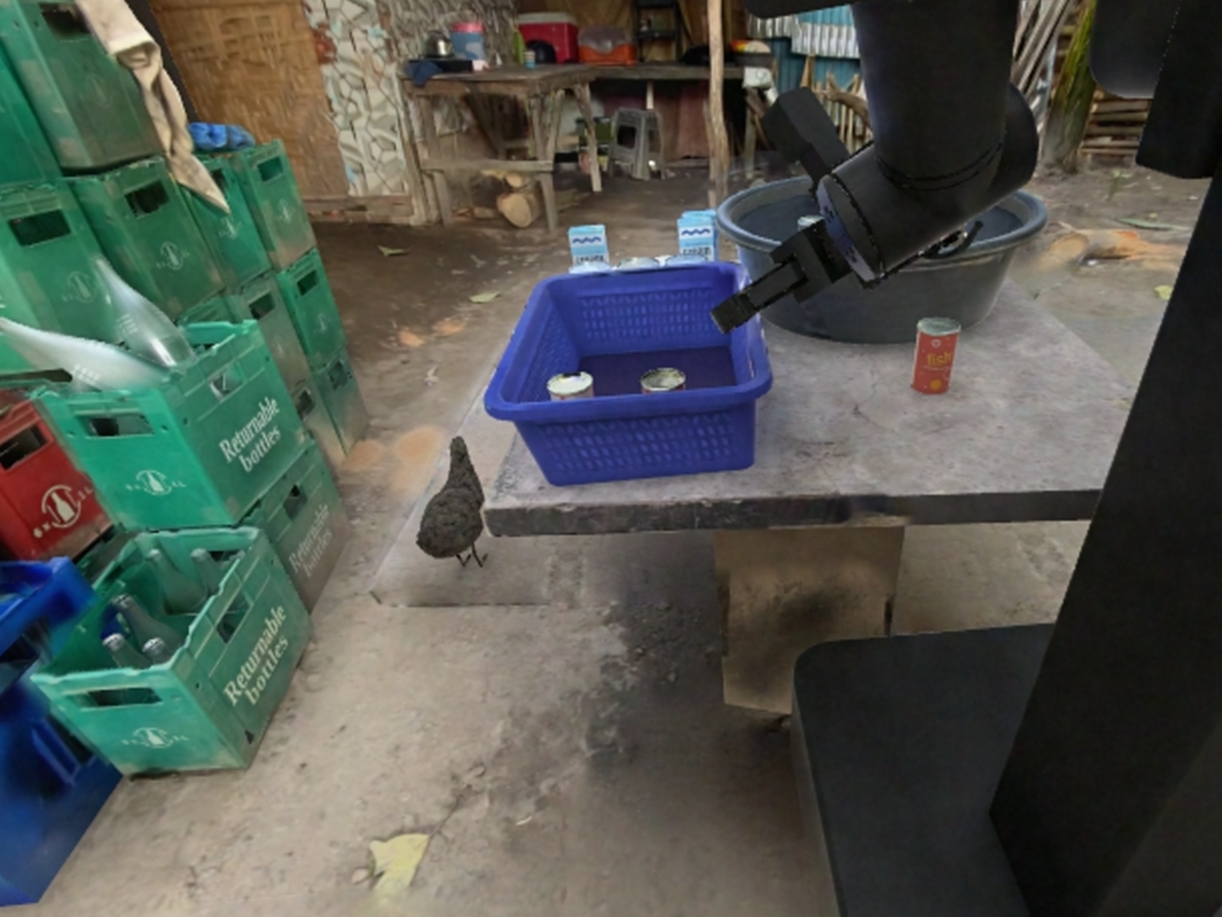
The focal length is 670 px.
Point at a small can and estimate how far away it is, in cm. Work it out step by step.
Position in the image: (929, 334)
Edge pixels: (927, 395), (940, 317)
Size in the image = sqrt((940 - 927)^2 + (395 - 317)^2) = 79 px
Physical size ≈ 10.0 cm
Distance = focal length * physical size / size in the image = 670 * 10.0 / 79 = 84.8 cm
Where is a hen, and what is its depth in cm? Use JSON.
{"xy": [455, 507], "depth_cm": 153.8}
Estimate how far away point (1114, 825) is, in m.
0.587
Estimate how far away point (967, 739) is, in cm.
95.0
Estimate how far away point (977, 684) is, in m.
1.023
